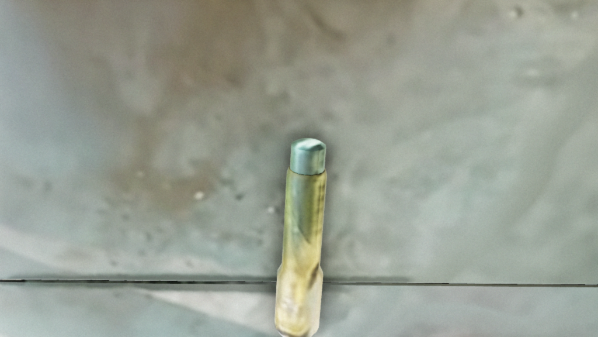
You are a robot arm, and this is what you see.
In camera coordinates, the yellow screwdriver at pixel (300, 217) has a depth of 19.9 centimeters.
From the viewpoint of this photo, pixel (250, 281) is 23.5 centimeters away.
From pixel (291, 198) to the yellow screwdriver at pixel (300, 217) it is 0.7 centimeters.
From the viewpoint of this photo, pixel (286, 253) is 20.6 centimeters away.
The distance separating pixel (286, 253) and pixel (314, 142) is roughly 3.9 centimeters.
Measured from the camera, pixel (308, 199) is 19.6 centimeters away.
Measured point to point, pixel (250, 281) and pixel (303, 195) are 5.6 centimeters apart.
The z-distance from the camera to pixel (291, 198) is 19.8 centimeters.
